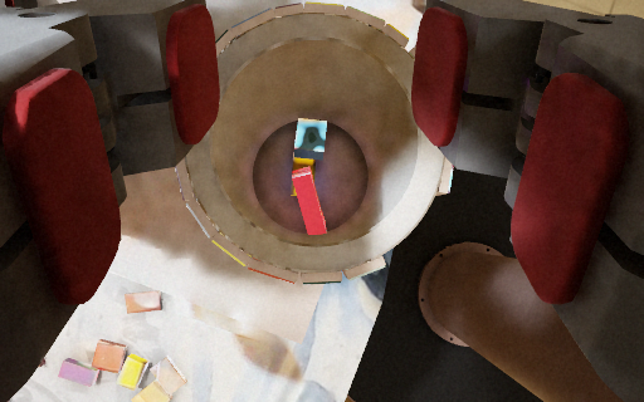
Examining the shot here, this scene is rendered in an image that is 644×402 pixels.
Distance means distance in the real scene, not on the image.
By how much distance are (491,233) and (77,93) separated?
90.9 centimetres

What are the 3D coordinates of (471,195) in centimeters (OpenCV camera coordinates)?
(28.1, -1.1, 90.2)

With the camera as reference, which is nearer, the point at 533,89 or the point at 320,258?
the point at 533,89

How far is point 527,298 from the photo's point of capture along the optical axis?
520 millimetres

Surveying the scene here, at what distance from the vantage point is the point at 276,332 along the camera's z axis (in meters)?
0.31

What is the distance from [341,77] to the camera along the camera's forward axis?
8.48 inches

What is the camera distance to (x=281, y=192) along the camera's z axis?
0.30m

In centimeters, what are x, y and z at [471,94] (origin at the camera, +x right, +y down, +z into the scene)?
(3.5, -2.5, 11.2)

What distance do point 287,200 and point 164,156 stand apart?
19.5cm

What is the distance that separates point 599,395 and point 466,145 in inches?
13.93

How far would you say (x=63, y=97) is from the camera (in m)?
0.06

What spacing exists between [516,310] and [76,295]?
0.54 m

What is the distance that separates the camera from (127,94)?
0.339ft

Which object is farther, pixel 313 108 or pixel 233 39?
pixel 313 108

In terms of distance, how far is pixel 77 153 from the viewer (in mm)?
65

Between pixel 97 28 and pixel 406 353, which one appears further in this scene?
pixel 406 353

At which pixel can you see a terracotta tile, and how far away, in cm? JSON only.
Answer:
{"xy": [147, 303], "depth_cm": 30.7}

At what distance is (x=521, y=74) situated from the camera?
0.322ft
